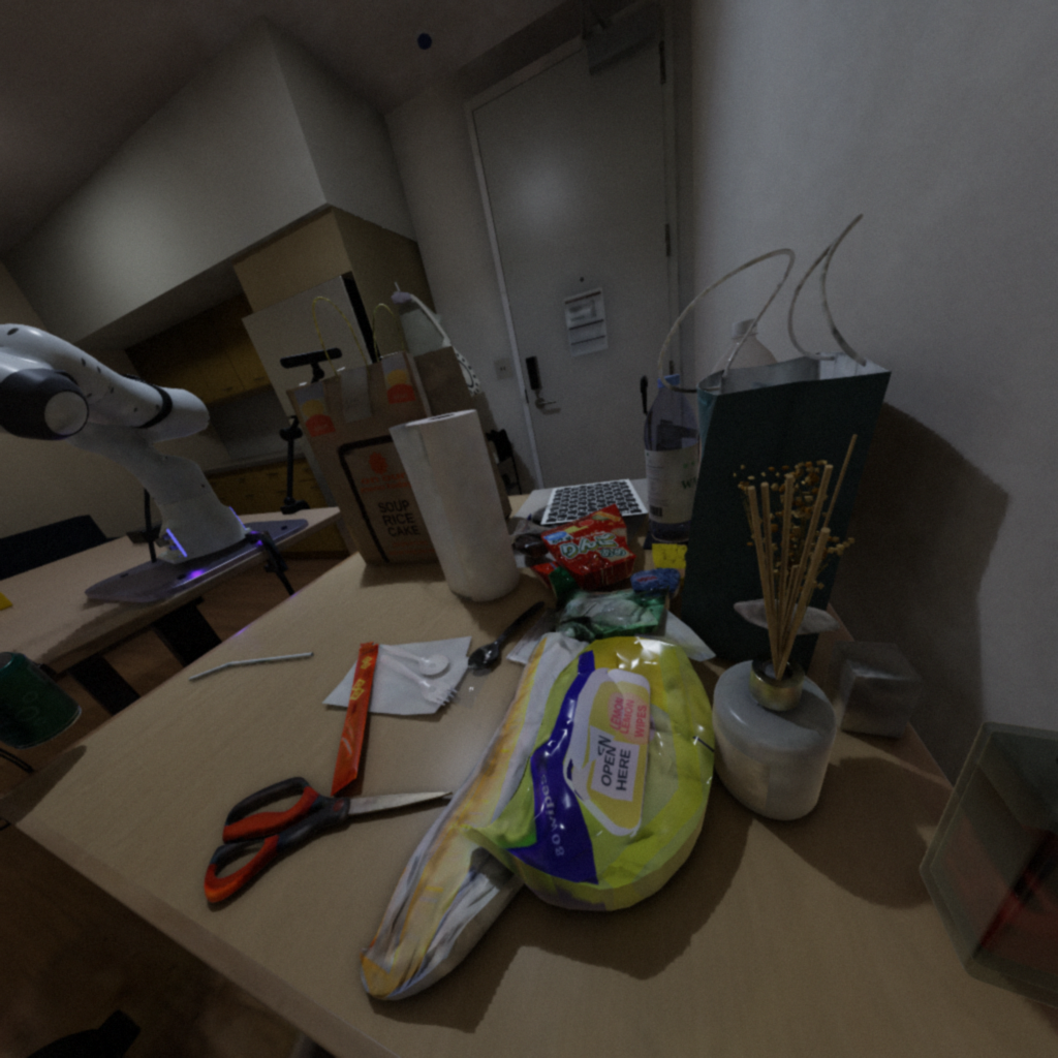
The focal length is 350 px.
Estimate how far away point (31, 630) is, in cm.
74.0
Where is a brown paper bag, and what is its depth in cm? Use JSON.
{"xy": [345, 429], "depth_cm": 64.4}
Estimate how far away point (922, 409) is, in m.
0.268
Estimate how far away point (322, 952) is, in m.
0.224
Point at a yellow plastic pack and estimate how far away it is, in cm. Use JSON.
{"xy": [598, 835], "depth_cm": 22.5}
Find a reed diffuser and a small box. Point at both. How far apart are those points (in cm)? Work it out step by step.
Reed diffuser: at (757, 719), depth ≈ 22.2 cm
Small box: at (882, 671), depth ≈ 25.3 cm
Difference in the image plane ≈ 11.4 cm
Depth difference = 25.3 - 22.2 = 3.1 cm
Distance = √(difference in the image plane² + depth difference²) = √(11.4² + 3.1²) = 11.8 cm
